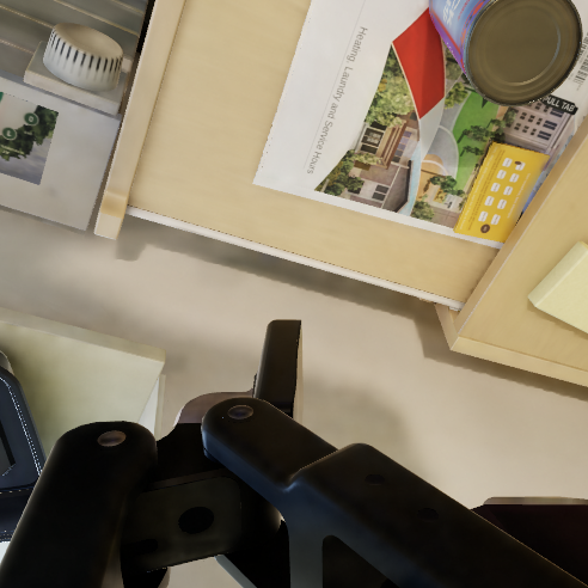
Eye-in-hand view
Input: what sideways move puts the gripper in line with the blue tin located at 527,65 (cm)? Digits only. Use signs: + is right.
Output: 7.7
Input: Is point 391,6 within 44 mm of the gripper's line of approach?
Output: no
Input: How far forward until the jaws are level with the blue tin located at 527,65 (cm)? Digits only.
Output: 32.9
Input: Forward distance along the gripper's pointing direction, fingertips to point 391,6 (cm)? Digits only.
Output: 42.3
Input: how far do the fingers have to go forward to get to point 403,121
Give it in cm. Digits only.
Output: 44.9
